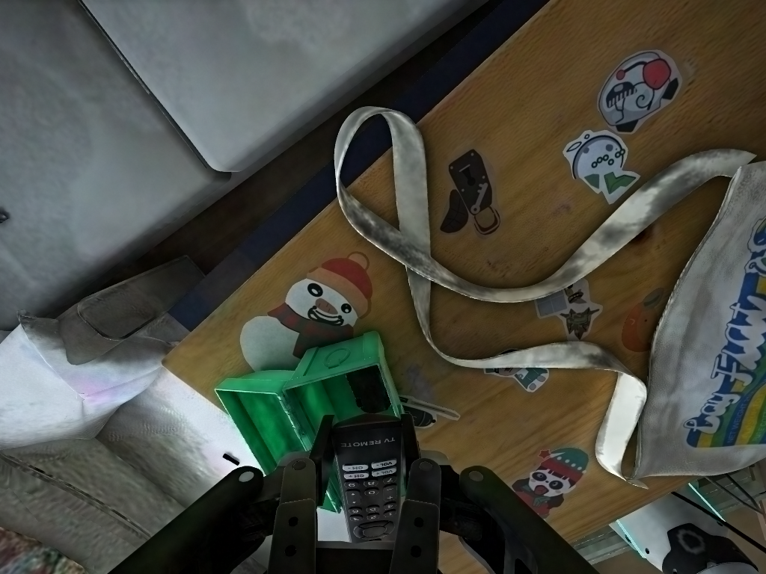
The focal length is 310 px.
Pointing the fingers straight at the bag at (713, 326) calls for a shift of 31 centimeters right and 3 centimeters up.
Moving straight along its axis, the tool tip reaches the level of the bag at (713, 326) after 12 centimeters.
